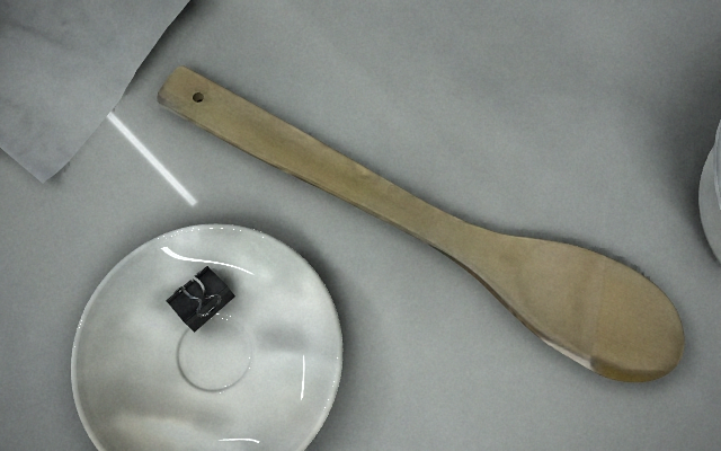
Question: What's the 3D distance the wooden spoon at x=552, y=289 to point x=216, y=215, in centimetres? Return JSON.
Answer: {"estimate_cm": 17.9}

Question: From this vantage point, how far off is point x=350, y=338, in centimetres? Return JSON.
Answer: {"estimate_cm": 26.8}

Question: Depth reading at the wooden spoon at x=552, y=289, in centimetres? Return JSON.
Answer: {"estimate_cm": 27.7}

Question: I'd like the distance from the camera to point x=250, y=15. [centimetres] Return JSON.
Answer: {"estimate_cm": 30.8}

